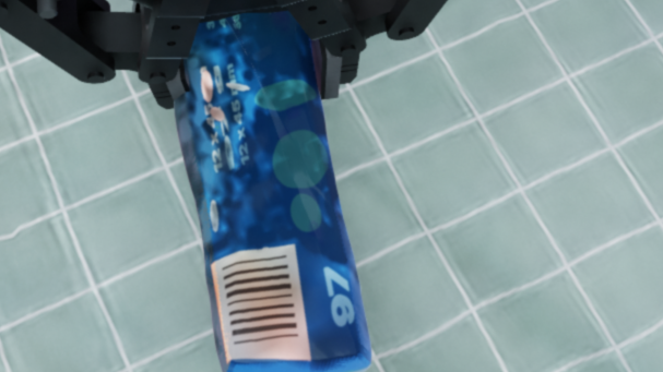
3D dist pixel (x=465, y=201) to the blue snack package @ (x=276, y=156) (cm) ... 12.6
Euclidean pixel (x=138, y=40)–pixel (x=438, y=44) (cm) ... 18.2
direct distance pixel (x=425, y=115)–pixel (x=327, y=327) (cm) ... 15.2
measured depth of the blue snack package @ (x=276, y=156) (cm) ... 27.1
